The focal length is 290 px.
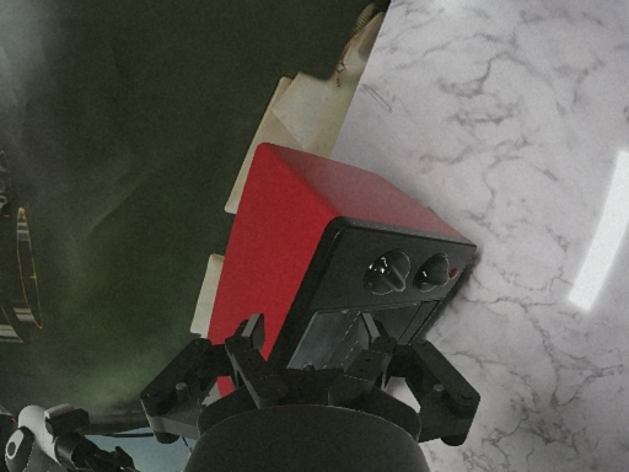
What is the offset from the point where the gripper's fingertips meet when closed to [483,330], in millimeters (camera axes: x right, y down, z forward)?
(176, 35, 65)

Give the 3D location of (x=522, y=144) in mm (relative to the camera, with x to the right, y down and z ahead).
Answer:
(208, -91, 231)

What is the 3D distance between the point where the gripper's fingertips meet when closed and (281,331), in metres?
0.029

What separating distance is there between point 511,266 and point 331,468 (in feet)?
0.891

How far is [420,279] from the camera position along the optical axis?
22.2 centimetres

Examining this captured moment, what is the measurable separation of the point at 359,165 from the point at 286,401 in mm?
395

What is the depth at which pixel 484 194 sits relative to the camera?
0.884 feet

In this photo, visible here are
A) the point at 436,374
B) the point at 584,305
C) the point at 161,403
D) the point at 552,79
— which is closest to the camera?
the point at 161,403

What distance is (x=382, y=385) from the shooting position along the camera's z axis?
0.411 feet

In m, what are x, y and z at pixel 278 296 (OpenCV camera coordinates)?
(-0.028, 0.046, 0.219)

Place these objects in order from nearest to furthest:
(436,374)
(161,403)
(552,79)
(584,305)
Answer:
(161,403), (436,374), (584,305), (552,79)

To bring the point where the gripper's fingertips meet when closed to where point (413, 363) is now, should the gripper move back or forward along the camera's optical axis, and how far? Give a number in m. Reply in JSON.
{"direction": "back", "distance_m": 0.054}

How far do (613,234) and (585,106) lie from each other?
0.120m

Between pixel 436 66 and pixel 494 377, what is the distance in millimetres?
378

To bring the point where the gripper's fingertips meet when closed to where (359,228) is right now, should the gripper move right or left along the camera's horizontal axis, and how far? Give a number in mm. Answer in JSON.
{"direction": "right", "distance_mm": 28}

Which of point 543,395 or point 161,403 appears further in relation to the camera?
point 543,395

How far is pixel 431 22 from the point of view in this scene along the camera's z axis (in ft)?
1.052

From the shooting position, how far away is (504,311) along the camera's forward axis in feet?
0.787

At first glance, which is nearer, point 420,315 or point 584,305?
point 584,305

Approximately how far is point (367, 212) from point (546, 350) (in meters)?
0.214

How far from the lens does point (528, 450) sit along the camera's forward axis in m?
0.179

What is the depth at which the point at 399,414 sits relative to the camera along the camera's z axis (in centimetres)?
8.9

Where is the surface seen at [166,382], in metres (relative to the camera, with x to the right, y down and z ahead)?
(-0.062, 0.062, 0.102)

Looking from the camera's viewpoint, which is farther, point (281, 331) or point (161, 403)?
point (281, 331)

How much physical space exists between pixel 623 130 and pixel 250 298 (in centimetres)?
38.5

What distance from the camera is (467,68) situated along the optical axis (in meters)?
0.281

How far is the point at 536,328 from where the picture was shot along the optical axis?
209 millimetres
